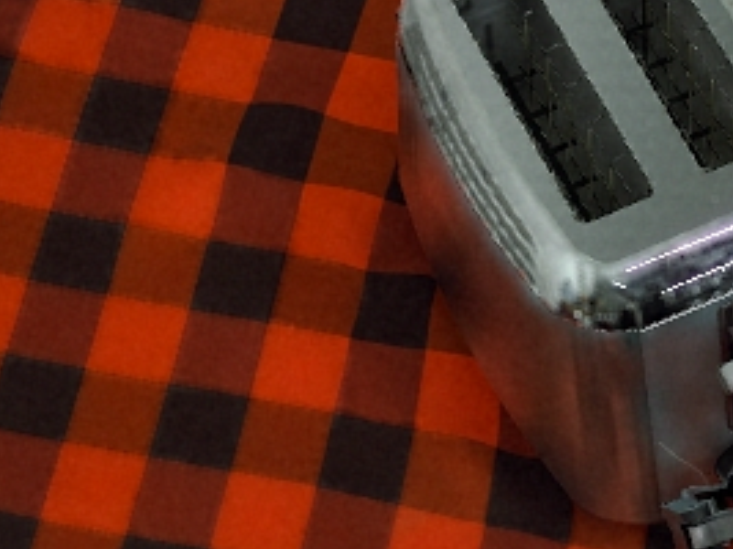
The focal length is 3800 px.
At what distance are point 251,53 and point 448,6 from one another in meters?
0.245

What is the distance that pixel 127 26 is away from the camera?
6.250 feet

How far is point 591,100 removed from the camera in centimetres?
166.1

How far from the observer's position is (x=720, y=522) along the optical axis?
1.583 metres

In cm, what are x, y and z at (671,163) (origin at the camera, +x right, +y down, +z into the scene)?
(12.9, -4.7, 161.4)

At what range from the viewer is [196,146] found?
1862 millimetres

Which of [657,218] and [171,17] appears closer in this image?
[657,218]

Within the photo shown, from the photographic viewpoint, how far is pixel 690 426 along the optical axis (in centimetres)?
166.6

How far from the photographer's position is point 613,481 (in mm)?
1687

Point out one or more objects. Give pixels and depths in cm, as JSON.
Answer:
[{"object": "silver toaster", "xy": [624, 292], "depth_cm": 158.9}]

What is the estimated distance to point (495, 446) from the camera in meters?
1.762

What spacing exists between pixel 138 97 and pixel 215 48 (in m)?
0.047

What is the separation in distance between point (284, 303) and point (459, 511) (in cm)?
14.3

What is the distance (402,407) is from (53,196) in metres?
0.212

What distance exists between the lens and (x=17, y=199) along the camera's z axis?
6.097 feet

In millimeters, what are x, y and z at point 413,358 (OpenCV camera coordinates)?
(22, 39, 1788)

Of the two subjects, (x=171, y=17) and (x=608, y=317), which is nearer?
(x=608, y=317)
